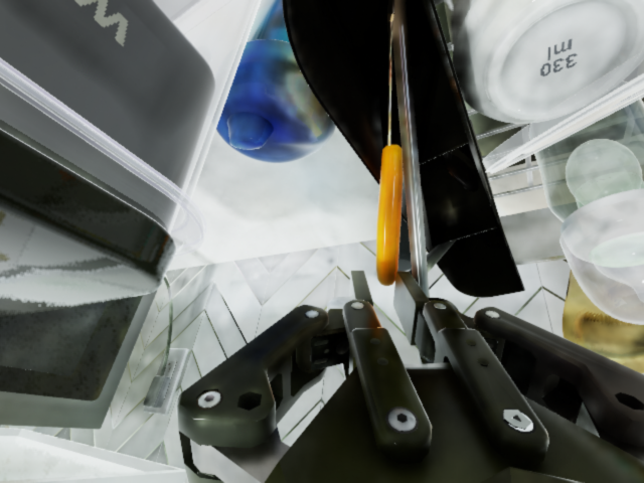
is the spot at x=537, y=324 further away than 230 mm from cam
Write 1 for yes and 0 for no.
1
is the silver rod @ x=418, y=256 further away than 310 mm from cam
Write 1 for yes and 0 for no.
0
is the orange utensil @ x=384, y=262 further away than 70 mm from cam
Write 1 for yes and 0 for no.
1
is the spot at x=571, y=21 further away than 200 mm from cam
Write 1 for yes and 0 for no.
0
